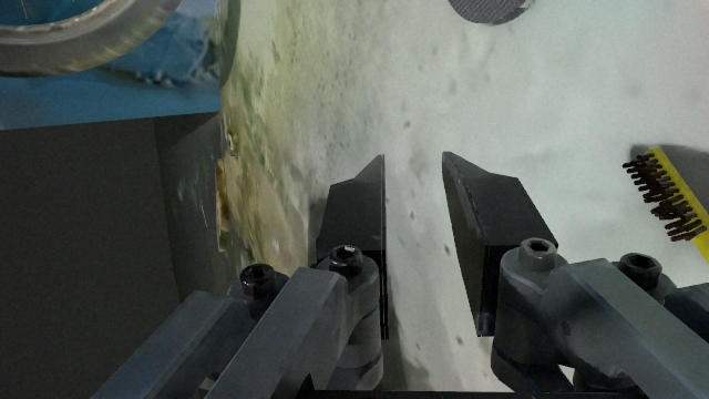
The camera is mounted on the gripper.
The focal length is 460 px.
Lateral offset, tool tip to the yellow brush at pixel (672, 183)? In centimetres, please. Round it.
Looks like 12 centimetres right.
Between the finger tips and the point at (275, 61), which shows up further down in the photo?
In the photo, the finger tips appear further down.
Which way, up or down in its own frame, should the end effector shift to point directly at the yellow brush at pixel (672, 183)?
The gripper should go down.
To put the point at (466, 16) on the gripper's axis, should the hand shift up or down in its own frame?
Shift up.
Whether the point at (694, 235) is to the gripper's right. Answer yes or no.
Yes.
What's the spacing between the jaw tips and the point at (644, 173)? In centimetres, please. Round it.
Around 14 centimetres, I'd say.
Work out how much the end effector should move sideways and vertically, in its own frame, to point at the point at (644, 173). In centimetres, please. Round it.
Shift 11 centimetres right and 4 centimetres down.
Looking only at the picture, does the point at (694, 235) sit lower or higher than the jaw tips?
In the picture, the point at (694, 235) appears lower than the jaw tips.
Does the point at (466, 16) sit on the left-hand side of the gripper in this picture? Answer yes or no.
No.
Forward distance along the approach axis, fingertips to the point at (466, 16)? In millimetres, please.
205 millimetres along the approach axis.
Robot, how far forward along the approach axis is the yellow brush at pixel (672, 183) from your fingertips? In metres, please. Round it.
Around 0.07 metres to go.
